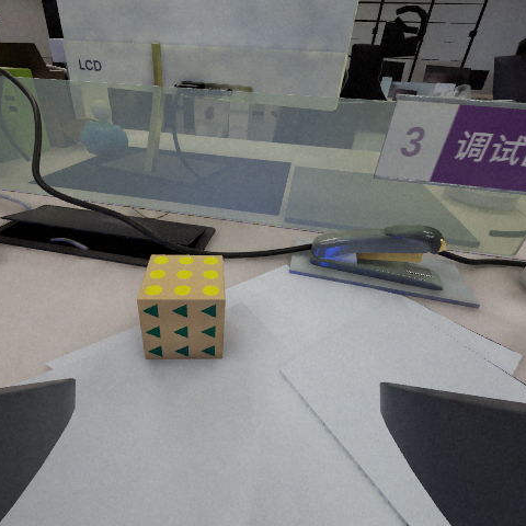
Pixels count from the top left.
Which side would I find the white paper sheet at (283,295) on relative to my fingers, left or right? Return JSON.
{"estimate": "right"}
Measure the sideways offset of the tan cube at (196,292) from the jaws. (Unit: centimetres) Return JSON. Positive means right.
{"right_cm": -2.1}
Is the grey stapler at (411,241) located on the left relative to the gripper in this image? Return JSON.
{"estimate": false}
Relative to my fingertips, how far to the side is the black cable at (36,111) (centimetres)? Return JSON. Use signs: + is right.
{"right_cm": -22.9}
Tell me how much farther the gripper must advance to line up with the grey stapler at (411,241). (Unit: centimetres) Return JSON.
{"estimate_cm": 20.9}
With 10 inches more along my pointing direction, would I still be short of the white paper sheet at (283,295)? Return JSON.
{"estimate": false}
